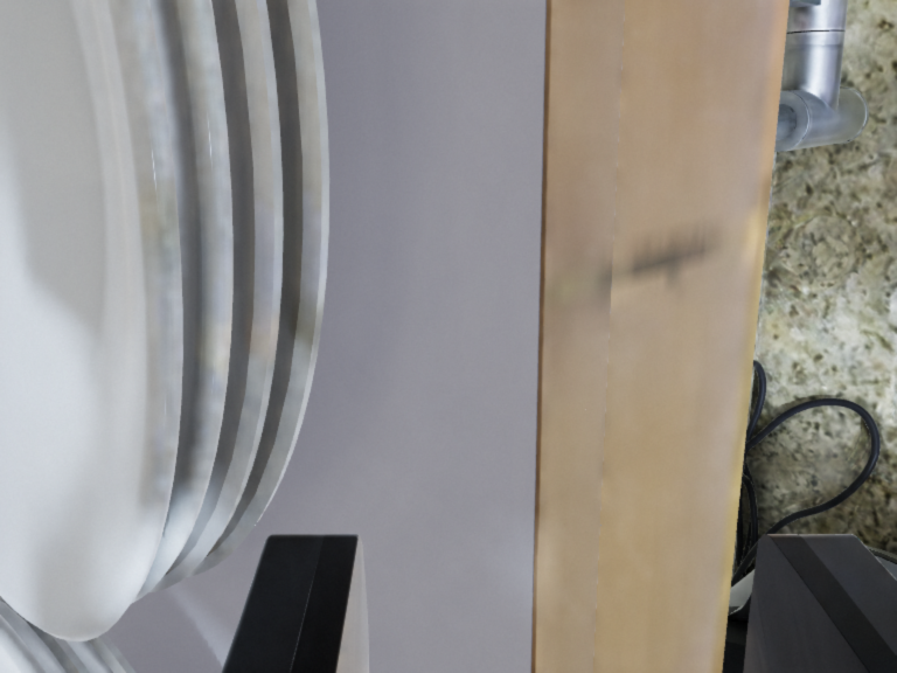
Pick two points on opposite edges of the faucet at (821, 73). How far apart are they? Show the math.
Physical span ≈ 8.6 cm
Endpoints: (821, 30), (821, 146)
Span in pixels = 146 - 30 = 116 px
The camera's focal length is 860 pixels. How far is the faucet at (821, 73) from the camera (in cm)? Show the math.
Depth = focal length · physical span / span in pixels = 860 · 8.6 / 116 = 63.8 cm
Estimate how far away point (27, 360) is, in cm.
19.2
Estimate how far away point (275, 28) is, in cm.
11.7
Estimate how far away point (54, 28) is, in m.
0.14
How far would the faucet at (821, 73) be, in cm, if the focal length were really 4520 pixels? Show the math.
Depth = focal length · physical span / span in pixels = 4520 · 8.6 / 116 = 335.1 cm
